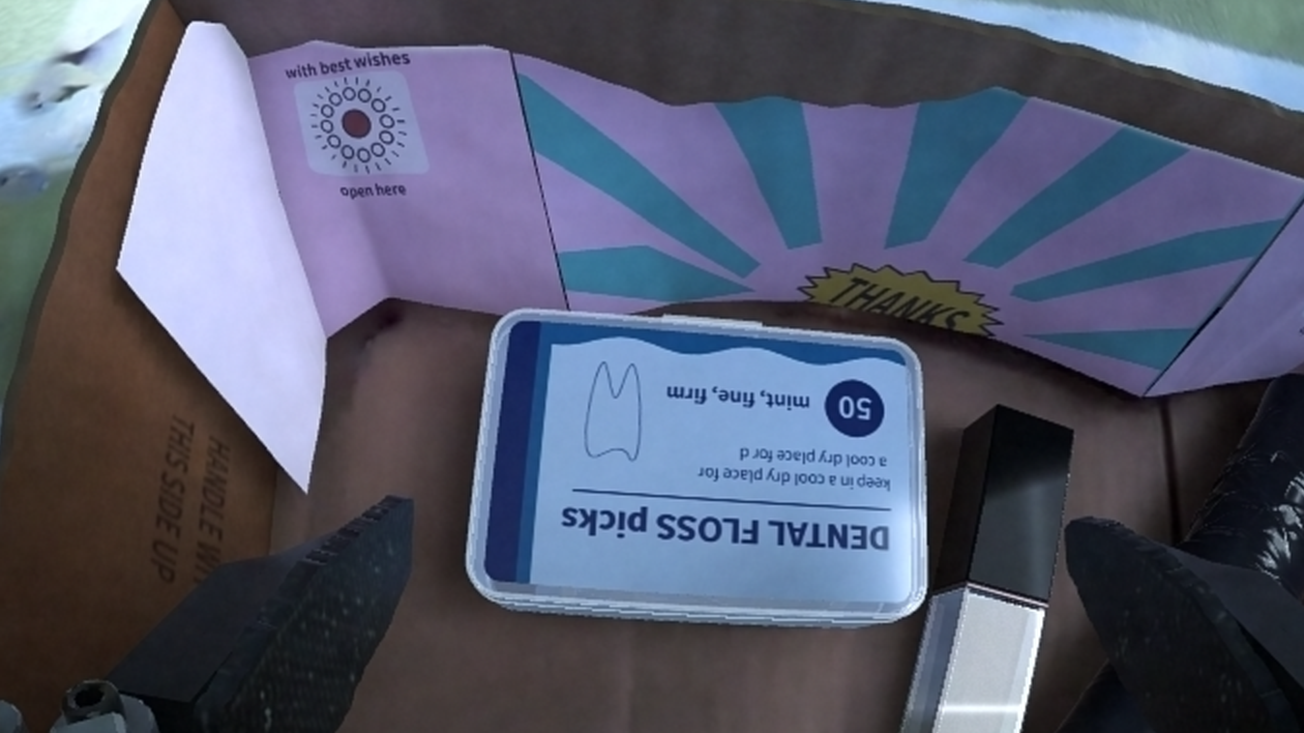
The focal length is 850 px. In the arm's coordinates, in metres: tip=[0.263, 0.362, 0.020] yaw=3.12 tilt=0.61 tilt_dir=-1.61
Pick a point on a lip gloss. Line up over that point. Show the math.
Lip gloss: pixel (1007, 554)
Spot straight below the gripper: (733, 534)
Error right in the image: about 0.058 m
Error up in the image: about -0.002 m
Image right, in the arm's axes = (cos(yaw), sin(yaw)) = (cos(3.12), sin(3.12)) = (-1.000, 0.022)
Image up, in the arm's axes = (-sin(yaw), cos(yaw)) = (-0.022, -1.000)
Move = error right * image right + error up * image up = 0.058 * (-1.000, 0.022) + (-0.002) * (-0.022, -1.000) = (-0.058, 0.003) m
New position = tip + move = (0.263, 0.362) + (-0.058, 0.003) = (0.205, 0.365) m
Length of the move = sqrt((-0.058)^2 + 0.003^2) = 0.058 m
Lined up before moving (within 0.02 m)? 0.058 >= 0.02, so no
